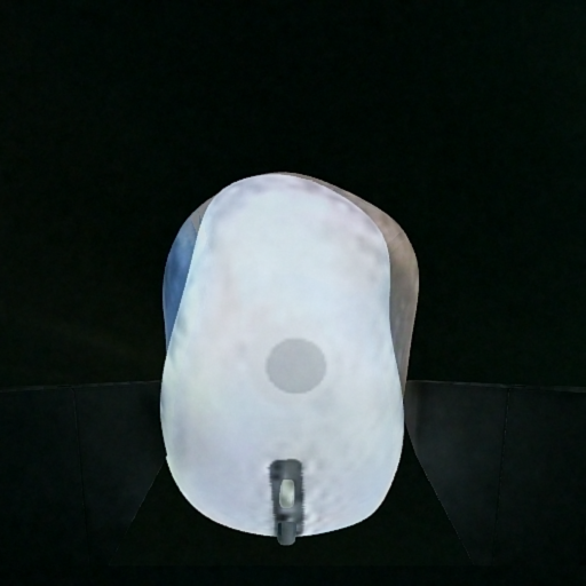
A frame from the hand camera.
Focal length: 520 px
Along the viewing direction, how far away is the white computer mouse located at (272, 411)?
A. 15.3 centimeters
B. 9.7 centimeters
B
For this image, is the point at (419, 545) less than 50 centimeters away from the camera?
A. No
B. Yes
B
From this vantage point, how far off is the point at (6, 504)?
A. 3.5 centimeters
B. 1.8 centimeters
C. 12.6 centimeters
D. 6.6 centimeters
D
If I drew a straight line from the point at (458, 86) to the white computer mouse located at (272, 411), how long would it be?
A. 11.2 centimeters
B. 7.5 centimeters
A
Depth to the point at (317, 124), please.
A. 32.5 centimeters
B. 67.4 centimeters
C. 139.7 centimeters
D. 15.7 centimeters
D
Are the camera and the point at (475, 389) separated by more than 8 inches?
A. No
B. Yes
A
